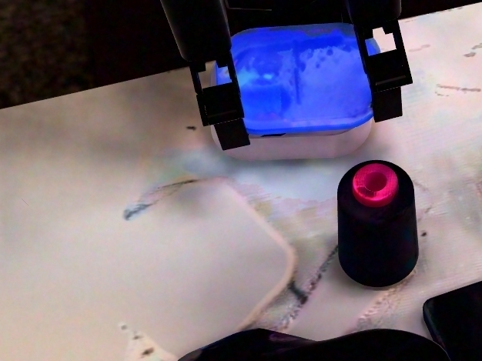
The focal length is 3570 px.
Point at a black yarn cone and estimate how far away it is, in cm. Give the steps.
Location: (368, 198)
Endpoints: (338, 224), (416, 222)
Span in the image = √((416 − 338)² + (224 − 222)²) = 78 px
Actual span ≈ 6.2 cm
Depth = focal length × actual span ÷ span in the image = 3570 × 6.2 ÷ 78 = 283.8 cm
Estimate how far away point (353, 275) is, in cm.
284.3
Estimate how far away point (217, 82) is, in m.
2.878
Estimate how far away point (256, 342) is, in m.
2.806
